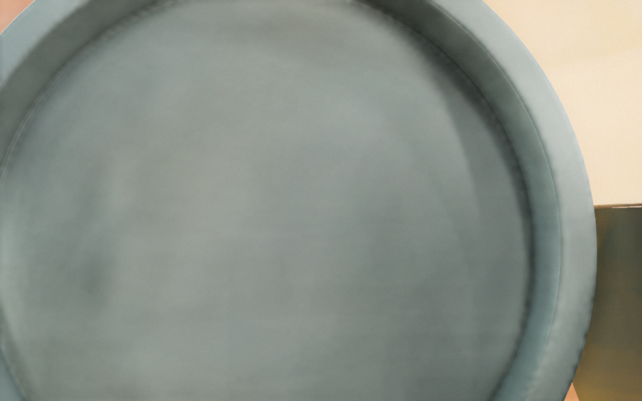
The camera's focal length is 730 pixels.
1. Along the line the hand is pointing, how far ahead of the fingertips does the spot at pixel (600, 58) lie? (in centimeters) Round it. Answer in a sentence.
Counting only the direction the gripper points, the spot at pixel (600, 58) is ahead of the jaw tips by 5 cm.
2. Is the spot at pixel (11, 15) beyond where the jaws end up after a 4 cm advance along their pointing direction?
Yep
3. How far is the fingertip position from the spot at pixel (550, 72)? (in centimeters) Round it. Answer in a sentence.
Distance from the claw tips to the spot at pixel (550, 72) is estimated at 7 cm.
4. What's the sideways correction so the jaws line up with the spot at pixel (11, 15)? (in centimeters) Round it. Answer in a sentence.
Seen from the wrist camera, the spot at pixel (11, 15) is offset from the fingertips by 5 cm to the left.
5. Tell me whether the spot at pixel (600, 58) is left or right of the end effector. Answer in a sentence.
Aligning the TCP with the spot at pixel (600, 58) requires a shift to the right.
